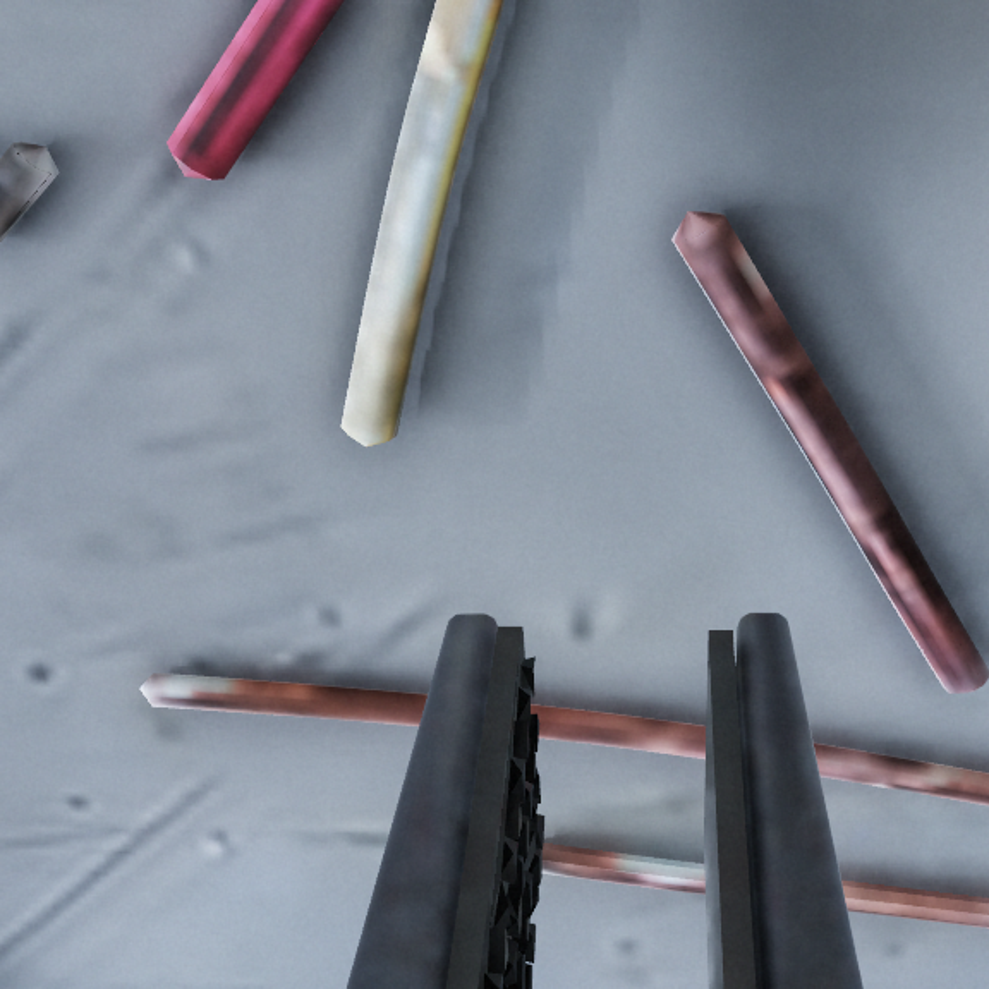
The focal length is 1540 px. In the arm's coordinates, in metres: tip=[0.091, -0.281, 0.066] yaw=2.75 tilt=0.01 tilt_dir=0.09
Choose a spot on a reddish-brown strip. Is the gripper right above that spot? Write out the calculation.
Reddish-brown strip: at (933, 622)
Going straight down, the gripper lands at: (630, 475)
Offset right in the picture ≈ 0.034 m
Offset up in the picture ≈ -0.016 m
Picture right, in the arm's axes = (cos(yaw), sin(yaw)) = (cos(2.75), sin(2.75)) = (-0.924, 0.382)
Picture up, in the arm's axes = (-sin(yaw), cos(yaw)) = (-0.382, -0.924)
Move = offset right × picture right + offset up × picture up = 0.034 × (-0.924, 0.382) + (-0.016) × (-0.382, -0.924) = (-0.025, 0.028) m
Goal = tip + move = (0.091, -0.281) + (-0.025, 0.028) = (0.066, -0.253) m
Length of the move = √((-0.025)² + 0.028²) = 0.038 m
Lined up (within 0.02 m)? 0.038 ≥ 0.02, so no
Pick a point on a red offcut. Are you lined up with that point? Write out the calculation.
Red offcut: at (200, 145)
Going straight down, the gripper lands at: (630, 475)
Offset right in the picture ≈ -0.040 m
Offset up in the picture ≈ 0.039 m
Picture right, in the arm's axes = (cos(yaw), sin(yaw)) = (cos(2.75), sin(2.75)) = (-0.924, 0.382)
Picture up, in the arm's axes = (-sin(yaw), cos(yaw)) = (-0.382, -0.924)
Move = offset right × picture right + offset up × picture up = -0.040 × (-0.924, 0.382) + 0.039 × (-0.382, -0.924) = (0.022, -0.051) m
Goal = tip + move = (0.091, -0.281) + (0.022, -0.051) = (0.113, -0.332) m
Length of the move = √(0.022² + (-0.051)²) = 0.056 m
Lined up (within 0.02 m)? 0.056 ≥ 0.02, so no
